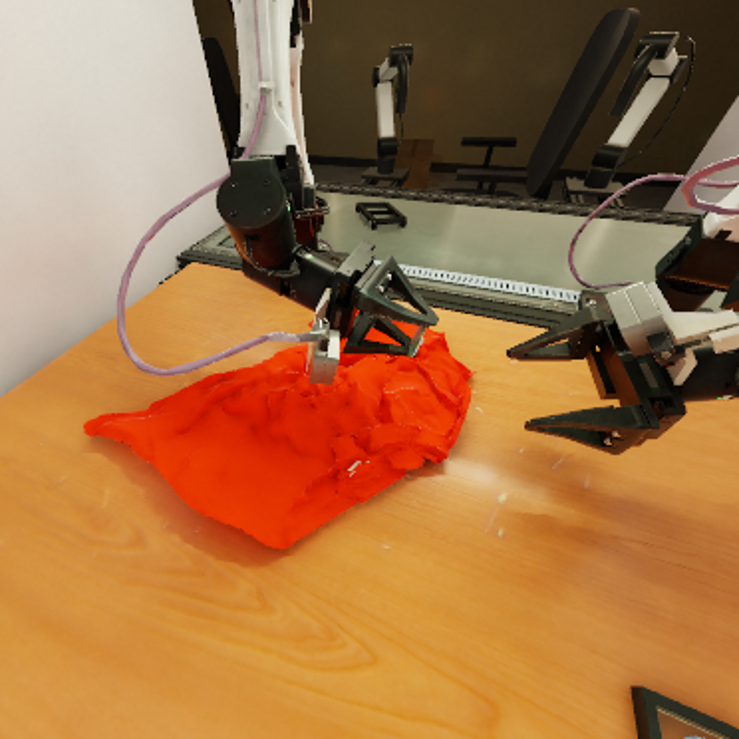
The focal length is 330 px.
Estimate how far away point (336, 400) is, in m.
0.420
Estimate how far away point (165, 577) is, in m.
0.310
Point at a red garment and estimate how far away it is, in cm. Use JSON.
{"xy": [221, 428], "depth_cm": 40.6}
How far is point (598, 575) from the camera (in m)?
0.296
